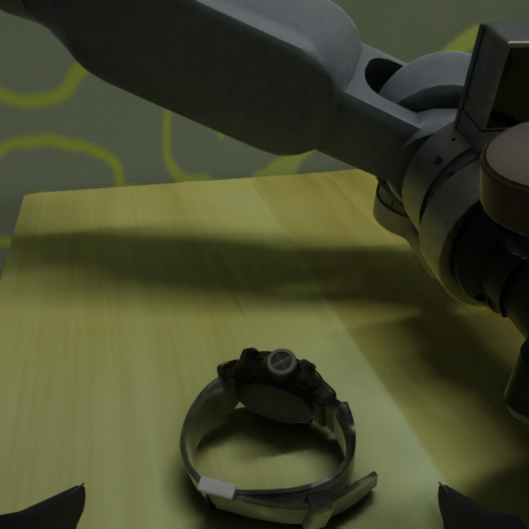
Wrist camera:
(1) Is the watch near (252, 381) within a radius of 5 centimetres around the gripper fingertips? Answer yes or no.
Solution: no
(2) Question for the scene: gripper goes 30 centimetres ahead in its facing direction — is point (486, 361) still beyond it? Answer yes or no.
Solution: no
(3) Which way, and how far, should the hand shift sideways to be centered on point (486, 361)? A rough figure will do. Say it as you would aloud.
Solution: twelve centimetres right
